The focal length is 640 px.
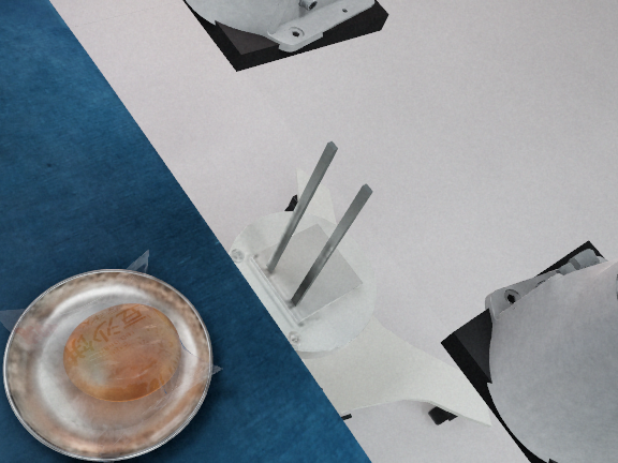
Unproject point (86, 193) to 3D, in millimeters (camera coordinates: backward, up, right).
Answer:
(-520, 31, -181)

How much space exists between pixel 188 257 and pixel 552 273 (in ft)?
1.082

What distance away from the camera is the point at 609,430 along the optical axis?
45.5 cm

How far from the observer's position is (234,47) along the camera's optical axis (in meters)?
0.631

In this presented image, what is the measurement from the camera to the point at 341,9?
705 millimetres

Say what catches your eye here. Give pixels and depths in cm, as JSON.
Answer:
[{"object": "wrapped pastry", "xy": [121, 373], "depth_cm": 41.1}]

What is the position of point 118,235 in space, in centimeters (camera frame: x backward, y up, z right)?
(-50.9, -0.3, -15.1)

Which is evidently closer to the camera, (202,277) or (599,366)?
(599,366)

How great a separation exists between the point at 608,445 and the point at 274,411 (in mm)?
246

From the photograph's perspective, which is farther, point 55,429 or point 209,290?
point 209,290

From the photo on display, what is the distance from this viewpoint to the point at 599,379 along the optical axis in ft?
1.426

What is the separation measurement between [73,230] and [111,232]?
0.092ft

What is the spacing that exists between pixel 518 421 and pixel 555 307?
0.095m

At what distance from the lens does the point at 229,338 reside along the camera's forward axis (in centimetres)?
49.2

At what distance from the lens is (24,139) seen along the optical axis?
1.737ft

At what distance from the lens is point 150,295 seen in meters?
0.485

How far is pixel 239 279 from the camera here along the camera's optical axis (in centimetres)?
52.1

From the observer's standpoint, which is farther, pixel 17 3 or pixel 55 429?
pixel 17 3
